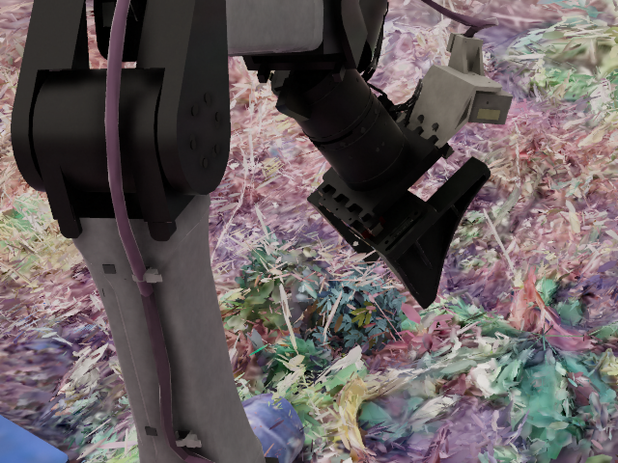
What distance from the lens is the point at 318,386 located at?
3.517 ft

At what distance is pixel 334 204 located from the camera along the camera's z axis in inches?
37.97

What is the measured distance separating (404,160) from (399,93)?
532 millimetres

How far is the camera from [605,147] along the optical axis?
1313 millimetres

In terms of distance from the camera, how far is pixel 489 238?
124.9 centimetres

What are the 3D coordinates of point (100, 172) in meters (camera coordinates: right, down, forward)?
(-0.101, -0.029, 0.618)

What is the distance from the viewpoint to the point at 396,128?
93.6cm

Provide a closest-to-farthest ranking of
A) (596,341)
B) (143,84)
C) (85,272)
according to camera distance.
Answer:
(143,84), (596,341), (85,272)

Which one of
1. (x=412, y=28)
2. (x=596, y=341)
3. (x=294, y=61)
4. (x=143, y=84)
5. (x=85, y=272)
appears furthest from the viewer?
(x=412, y=28)

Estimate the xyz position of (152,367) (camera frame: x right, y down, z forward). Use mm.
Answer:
(-83, 72, 675)

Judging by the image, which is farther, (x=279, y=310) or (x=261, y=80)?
(x=279, y=310)

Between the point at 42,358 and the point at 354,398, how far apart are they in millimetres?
339

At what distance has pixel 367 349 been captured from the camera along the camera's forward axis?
3.686 feet

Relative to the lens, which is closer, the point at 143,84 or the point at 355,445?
the point at 143,84

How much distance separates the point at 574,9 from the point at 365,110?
29.10 inches

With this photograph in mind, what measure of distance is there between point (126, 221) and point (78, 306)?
2.074ft

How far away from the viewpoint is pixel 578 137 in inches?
51.84

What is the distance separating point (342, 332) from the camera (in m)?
1.149

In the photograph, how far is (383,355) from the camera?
1129 mm

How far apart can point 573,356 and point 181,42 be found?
1.908 ft

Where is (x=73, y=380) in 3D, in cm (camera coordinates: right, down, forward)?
(-21.1, 13.4, 114.6)

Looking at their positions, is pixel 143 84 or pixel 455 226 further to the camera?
pixel 455 226

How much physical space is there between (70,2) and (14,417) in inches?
22.91
